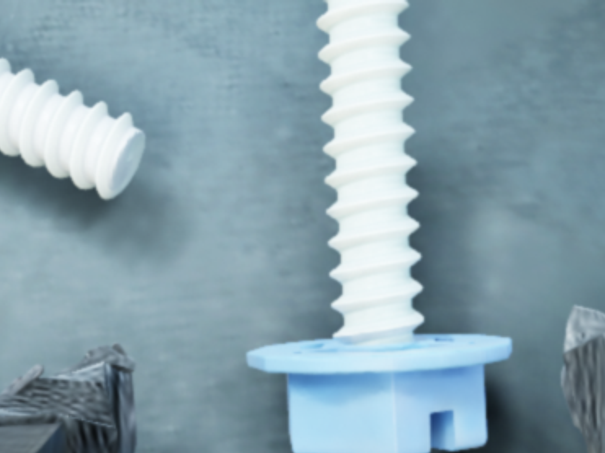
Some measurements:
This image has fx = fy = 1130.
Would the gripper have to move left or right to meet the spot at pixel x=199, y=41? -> Left
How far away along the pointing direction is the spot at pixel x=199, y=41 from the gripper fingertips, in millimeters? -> 48 mm
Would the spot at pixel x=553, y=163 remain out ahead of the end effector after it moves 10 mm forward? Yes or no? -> Yes
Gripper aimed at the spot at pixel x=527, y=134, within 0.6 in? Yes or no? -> No
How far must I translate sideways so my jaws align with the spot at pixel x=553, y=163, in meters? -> Right: 0.033 m
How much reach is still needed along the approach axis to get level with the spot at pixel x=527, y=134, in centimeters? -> 3.4 cm
